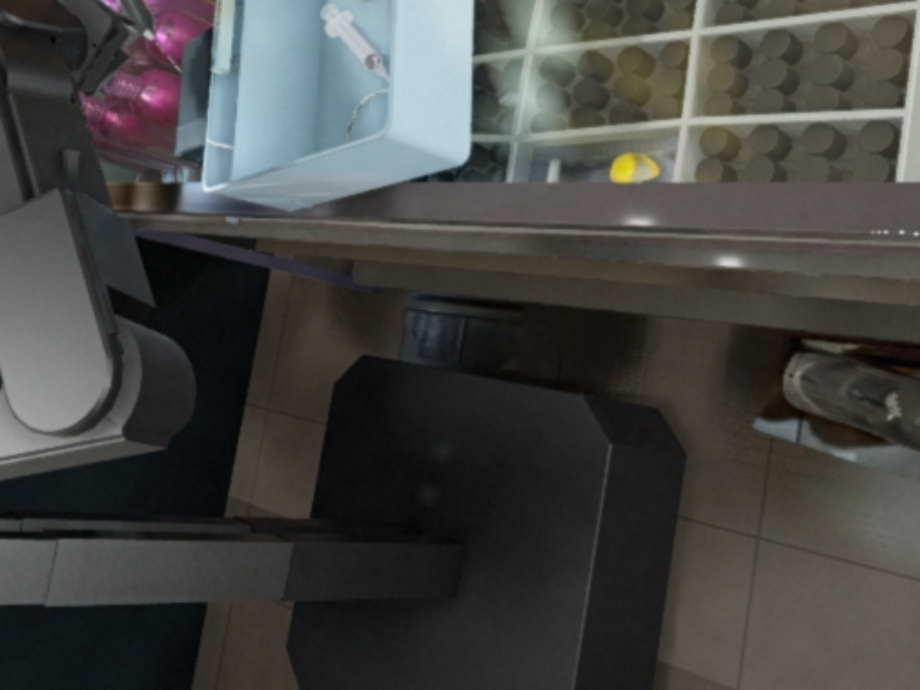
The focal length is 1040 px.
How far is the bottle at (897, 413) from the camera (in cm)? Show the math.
Actual span ~ 8.8 cm
Edges: (889, 440), (910, 377)
Apparent span = sqrt((910 - 889)**2 + (440 - 377)**2) = 66 px
Depth = focal length * actual span / apparent span = 1040 * 8.8 / 66 = 138.7 cm
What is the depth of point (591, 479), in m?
1.48
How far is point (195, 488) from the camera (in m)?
2.41
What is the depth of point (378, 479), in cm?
178.6
